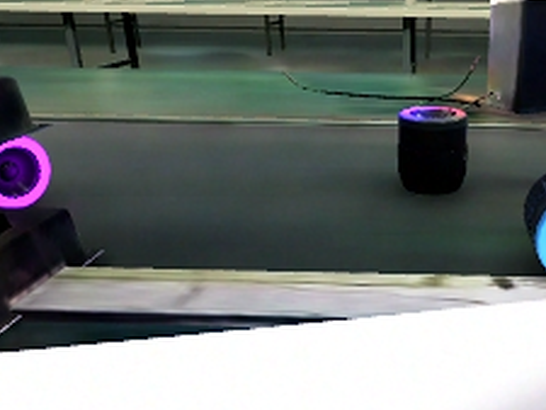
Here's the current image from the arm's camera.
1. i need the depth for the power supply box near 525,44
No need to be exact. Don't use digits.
Sixty-eight centimetres.
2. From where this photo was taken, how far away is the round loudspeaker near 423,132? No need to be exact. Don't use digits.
Forty-six centimetres.
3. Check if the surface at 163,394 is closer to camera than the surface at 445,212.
Yes.
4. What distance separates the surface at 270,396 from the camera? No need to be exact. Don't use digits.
Twenty centimetres.
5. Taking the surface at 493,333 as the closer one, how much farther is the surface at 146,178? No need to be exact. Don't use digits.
Thirty-seven centimetres.
